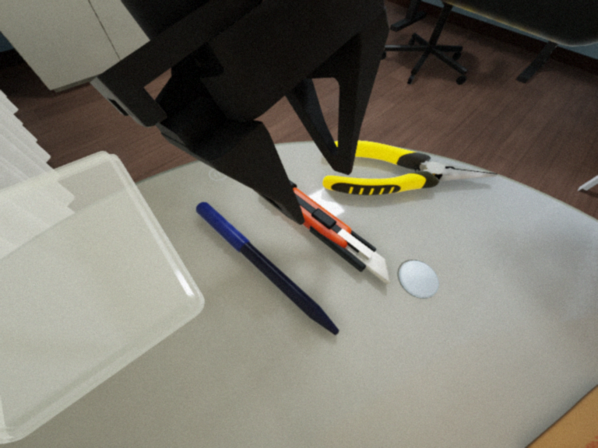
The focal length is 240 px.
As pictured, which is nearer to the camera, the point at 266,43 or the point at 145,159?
the point at 266,43

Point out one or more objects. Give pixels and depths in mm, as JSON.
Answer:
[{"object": "orange-handled cutter", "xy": [354, 249], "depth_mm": 174}, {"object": "light grey disc", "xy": [417, 278], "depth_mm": 173}]

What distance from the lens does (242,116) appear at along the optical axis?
7.5cm

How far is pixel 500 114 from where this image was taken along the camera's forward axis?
154.4 centimetres

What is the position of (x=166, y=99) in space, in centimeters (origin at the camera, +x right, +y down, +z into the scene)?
(-5.6, -5.2, 10.2)

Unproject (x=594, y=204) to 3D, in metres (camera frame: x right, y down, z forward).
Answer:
(1.426, -0.092, 1.177)

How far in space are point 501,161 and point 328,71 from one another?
64.61 inches

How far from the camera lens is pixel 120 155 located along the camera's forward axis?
1229 millimetres

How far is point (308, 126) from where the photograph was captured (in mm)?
147

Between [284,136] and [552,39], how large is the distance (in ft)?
4.64

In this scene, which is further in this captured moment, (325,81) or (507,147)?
(325,81)

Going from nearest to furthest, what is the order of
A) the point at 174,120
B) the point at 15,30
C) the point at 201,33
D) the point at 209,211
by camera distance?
the point at 201,33 < the point at 174,120 < the point at 209,211 < the point at 15,30

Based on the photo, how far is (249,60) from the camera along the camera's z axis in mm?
67

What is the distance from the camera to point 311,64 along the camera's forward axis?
0.08 metres

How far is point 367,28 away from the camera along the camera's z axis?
8.7 cm

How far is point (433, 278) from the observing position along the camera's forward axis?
0.570 ft

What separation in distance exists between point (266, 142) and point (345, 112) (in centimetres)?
5.6

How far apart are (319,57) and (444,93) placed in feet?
6.65
